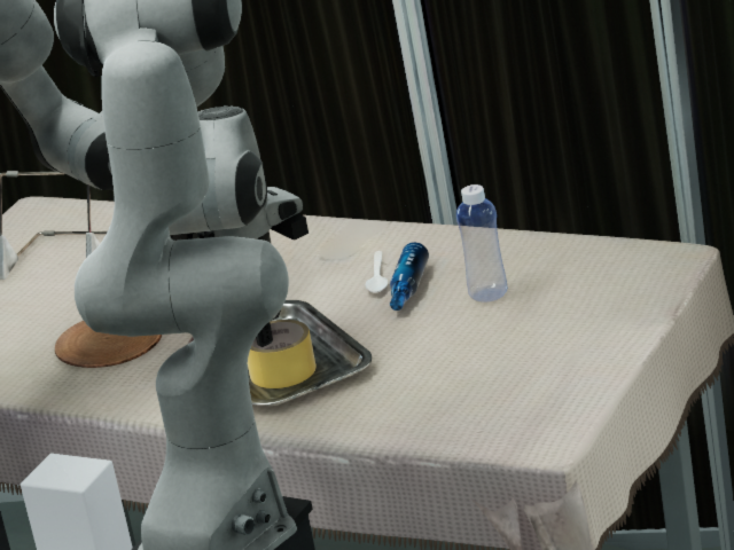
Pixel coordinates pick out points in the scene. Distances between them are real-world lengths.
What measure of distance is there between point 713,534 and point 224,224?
4.020ft

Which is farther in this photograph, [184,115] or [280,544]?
[280,544]

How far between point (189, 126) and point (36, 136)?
0.676 metres

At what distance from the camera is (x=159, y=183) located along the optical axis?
299.3cm

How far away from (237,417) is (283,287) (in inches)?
7.23

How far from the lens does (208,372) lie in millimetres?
3089

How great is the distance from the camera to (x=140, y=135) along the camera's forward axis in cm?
297.3

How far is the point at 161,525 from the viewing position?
3140mm

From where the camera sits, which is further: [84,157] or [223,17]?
[84,157]

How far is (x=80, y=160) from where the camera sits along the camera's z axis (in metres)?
3.542

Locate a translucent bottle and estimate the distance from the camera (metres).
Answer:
(486, 268), 3.638 metres

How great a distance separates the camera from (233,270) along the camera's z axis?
303.6 cm

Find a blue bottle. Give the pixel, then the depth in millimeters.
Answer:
(407, 269), 3707 millimeters

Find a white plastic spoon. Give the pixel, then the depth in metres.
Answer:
(375, 283), 3.765 metres

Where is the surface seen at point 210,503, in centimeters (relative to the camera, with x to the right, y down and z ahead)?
(-18.8, 27.4, 313.2)

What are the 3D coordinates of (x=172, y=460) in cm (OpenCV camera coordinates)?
(-23.6, 22.5, 317.0)

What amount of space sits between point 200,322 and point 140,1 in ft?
1.245

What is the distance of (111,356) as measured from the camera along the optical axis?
3.684 m

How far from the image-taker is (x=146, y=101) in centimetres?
296.1

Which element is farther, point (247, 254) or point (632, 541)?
point (632, 541)

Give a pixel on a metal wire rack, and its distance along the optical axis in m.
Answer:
[5, 246], 3.975 m
